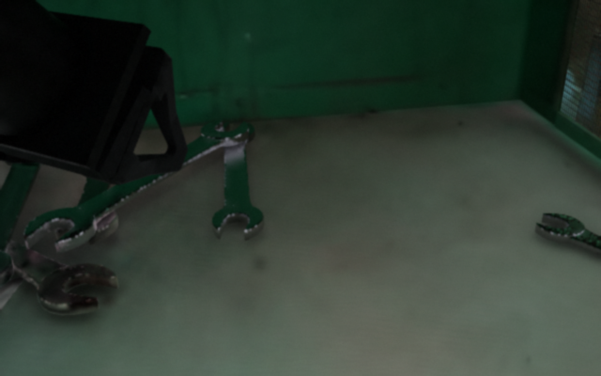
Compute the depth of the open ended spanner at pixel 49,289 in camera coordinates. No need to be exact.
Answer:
approximately 31 centimeters
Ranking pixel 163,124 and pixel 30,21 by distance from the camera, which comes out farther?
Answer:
pixel 163,124
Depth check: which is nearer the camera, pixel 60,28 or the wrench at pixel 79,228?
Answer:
pixel 60,28
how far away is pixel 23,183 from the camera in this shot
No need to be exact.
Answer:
approximately 40 centimeters
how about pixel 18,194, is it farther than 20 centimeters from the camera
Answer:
yes
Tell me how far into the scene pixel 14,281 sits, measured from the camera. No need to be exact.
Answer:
approximately 32 centimeters
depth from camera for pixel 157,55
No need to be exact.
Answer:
approximately 31 centimeters
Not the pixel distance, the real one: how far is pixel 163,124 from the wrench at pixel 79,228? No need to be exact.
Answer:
approximately 7 centimeters
